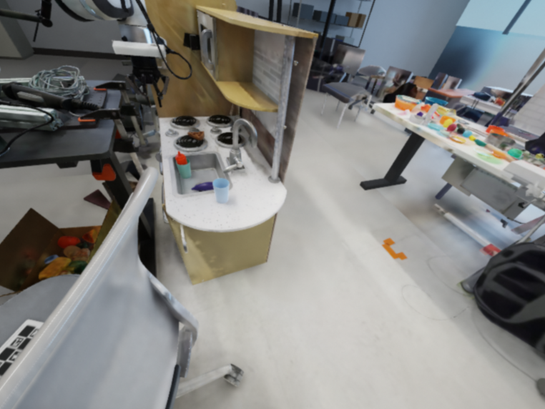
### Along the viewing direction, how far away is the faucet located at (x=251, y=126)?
619 millimeters.

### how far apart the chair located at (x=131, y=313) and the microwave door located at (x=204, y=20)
888 millimeters.

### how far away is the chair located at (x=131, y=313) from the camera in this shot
325 millimeters.

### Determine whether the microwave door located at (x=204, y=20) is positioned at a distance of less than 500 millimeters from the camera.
No.

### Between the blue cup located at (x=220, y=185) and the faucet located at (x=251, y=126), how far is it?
205 millimeters.

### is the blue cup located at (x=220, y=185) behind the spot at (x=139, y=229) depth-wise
No.

